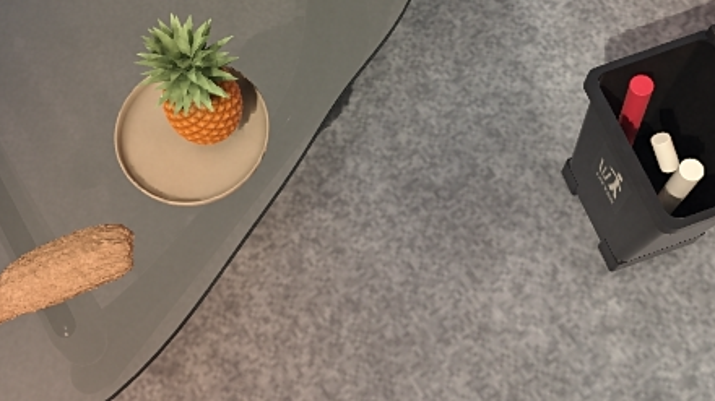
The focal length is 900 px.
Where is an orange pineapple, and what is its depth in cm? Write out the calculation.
Position in the image: (216, 106)
Edges: (139, 84), (232, 75)
Size in the image = sqrt((232 - 139)^2 + (84 - 75)^2) = 93 px
Physical size ≈ 10.6 cm
Depth = focal length * physical size / size in the image = 900 * 10.6 / 93 = 102.6 cm
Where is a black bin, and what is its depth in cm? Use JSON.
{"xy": [697, 117], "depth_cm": 130.6}
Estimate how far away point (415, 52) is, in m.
1.624
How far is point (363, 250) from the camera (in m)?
1.485
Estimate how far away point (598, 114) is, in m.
1.201
